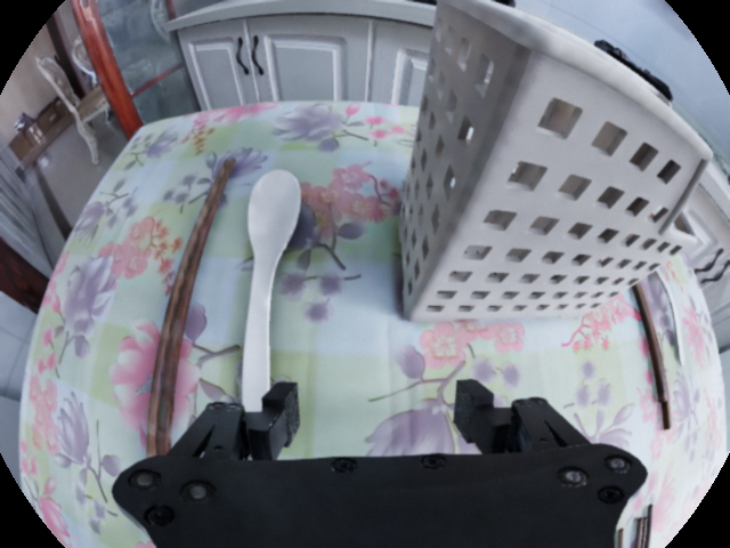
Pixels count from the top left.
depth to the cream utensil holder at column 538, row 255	9.2 centimetres
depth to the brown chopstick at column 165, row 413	11.9 centimetres
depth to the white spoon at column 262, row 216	18.7 centimetres
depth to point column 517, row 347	15.7 centimetres
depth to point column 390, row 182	22.0 centimetres
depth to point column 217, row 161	22.8 centimetres
